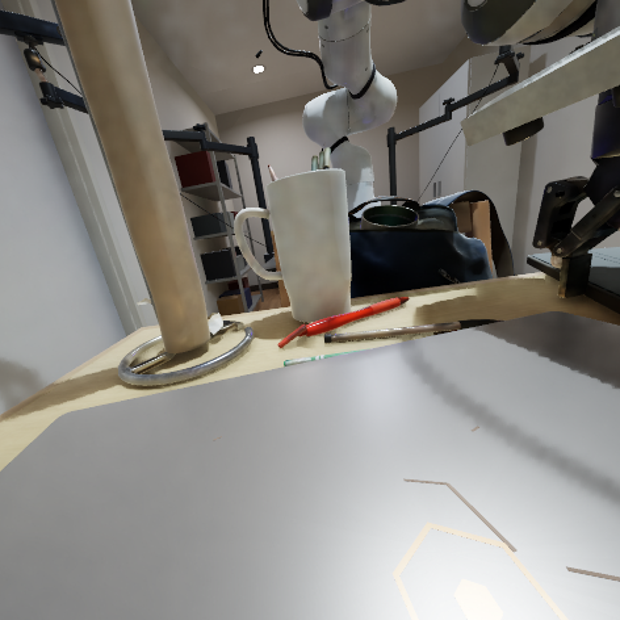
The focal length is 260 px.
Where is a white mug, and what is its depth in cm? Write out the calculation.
Pixel: (317, 250)
Endpoints: (287, 176), (298, 320)
Apparent size = sqrt((298 - 287)^2 + (320 - 176)^2) = 144 px
Real size: about 15.0 cm
Depth = focal length * real size / apparent size = 260 * 15.0 / 144 = 27.1 cm
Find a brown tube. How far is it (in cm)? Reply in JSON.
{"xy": [177, 301], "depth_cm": 23.7}
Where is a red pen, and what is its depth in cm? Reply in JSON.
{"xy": [332, 322], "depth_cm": 26.3}
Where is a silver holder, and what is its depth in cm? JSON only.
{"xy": [133, 376], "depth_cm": 22.0}
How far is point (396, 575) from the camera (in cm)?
6.5
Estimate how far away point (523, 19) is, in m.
0.200
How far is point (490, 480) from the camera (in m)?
0.083
